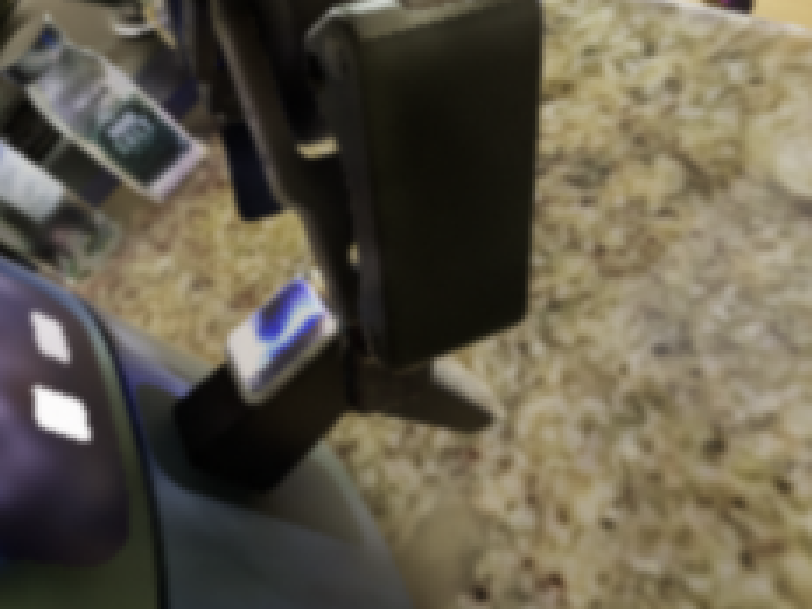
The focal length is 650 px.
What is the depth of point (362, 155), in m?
0.087
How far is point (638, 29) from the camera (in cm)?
39.5
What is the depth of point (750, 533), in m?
0.246
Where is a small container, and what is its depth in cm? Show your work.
Location: (152, 169)
Endpoints: (49, 67), (185, 176)
Apparent size = sqrt((185 - 49)^2 + (176 - 67)^2) = 174 px
Real size: about 13.6 cm
Distance from the camera = focal length * real size / apparent size = 650 * 13.6 / 174 = 50.8 cm
